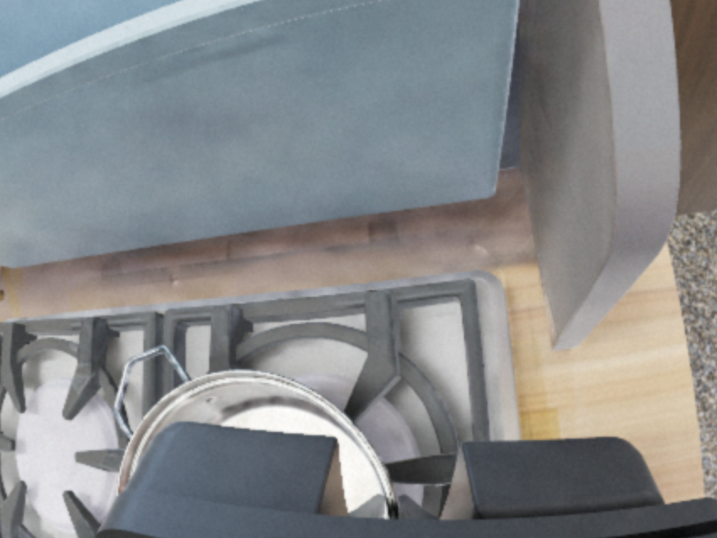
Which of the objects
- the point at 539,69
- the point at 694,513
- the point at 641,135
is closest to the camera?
the point at 694,513

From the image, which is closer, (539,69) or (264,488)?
(264,488)

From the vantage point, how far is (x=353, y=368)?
20.2 centimetres

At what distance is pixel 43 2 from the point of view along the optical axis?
106 mm

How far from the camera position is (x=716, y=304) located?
24.81 inches

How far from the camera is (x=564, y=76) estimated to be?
8.8cm

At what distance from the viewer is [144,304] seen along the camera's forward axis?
0.255m

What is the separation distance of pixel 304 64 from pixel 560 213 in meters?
0.077

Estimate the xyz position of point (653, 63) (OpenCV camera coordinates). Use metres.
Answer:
(0.039, -0.027, 0.057)

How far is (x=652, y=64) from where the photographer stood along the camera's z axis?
0.189 ft

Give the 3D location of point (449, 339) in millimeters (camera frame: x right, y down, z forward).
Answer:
(34, 27, 195)

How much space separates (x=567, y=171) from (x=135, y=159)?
9.5 cm

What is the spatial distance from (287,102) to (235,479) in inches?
2.60

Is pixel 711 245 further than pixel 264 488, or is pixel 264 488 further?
pixel 711 245

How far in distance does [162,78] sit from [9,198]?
0.083m

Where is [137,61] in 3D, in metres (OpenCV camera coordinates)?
(-0.032, -0.029, 0.066)

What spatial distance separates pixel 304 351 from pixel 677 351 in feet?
0.492

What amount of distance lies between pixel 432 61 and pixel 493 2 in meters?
0.017

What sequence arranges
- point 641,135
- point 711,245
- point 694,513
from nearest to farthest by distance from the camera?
point 694,513, point 641,135, point 711,245

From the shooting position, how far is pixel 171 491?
0.145 ft

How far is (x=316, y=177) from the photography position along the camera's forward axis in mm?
134

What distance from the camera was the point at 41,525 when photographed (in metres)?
0.226
